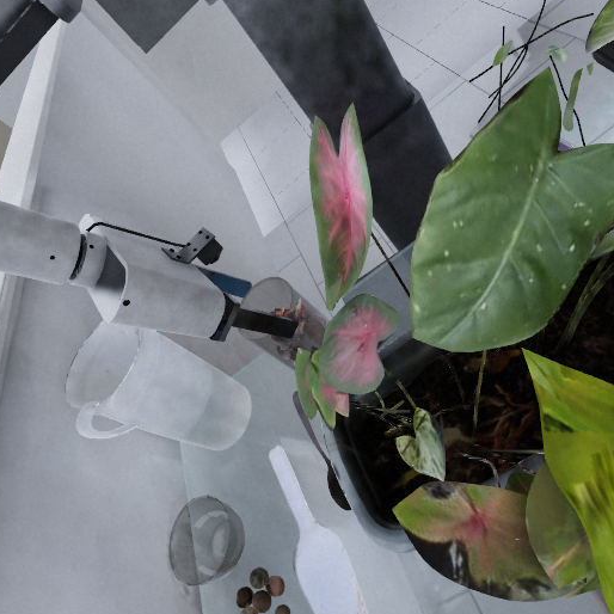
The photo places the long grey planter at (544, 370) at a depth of 15 centimetres.
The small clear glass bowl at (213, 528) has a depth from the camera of 62 centimetres.
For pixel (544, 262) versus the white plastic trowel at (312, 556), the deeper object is the white plastic trowel at (312, 556).
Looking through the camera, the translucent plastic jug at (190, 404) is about 58 centimetres away.
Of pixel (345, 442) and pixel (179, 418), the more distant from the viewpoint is pixel (179, 418).
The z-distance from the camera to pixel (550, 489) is 18 centimetres.
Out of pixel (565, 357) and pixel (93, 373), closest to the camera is pixel (565, 357).
